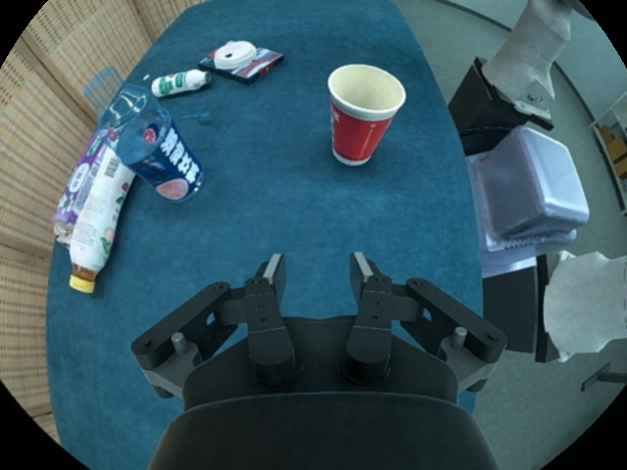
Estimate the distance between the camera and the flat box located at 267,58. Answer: Looks like 14 inches.
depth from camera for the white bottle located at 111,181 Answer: 10 inches from the camera.
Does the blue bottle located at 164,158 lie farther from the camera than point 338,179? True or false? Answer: False.
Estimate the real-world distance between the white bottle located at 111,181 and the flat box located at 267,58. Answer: ~13 inches
